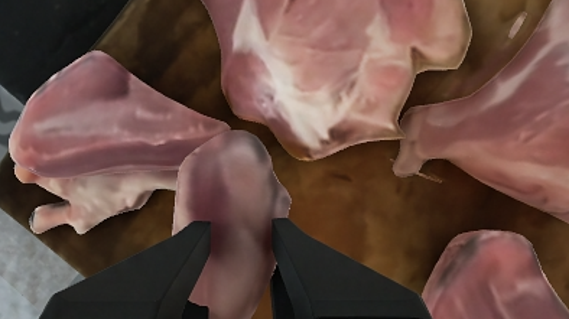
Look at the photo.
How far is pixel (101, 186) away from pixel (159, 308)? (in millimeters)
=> Approximately 141 mm
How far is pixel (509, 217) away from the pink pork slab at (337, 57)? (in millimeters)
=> Approximately 113 mm
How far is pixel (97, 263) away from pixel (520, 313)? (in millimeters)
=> Approximately 182 mm
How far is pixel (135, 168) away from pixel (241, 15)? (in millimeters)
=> Approximately 80 mm
